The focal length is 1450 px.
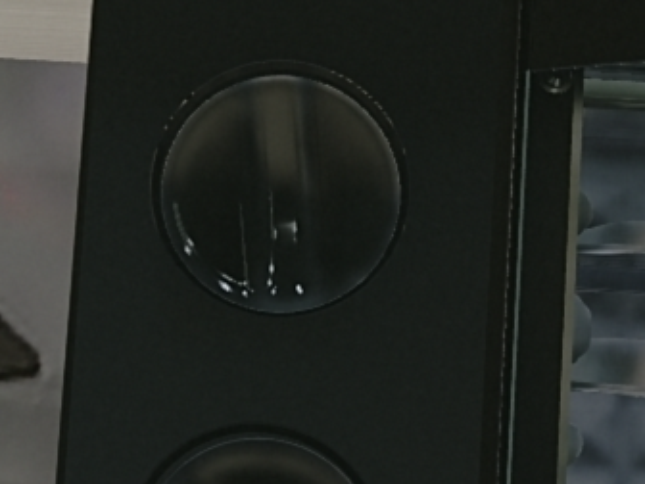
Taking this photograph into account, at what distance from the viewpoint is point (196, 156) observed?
217 millimetres

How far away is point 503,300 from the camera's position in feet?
0.74

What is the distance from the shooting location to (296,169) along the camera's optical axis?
0.21 metres

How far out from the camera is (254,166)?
212 millimetres

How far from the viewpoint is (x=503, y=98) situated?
0.23 meters

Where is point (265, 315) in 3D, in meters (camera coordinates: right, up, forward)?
(-0.009, -0.011, 0.222)

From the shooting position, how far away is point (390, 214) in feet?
0.72

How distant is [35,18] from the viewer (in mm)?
472

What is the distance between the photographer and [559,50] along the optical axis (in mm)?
229

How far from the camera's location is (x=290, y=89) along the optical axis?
0.701ft
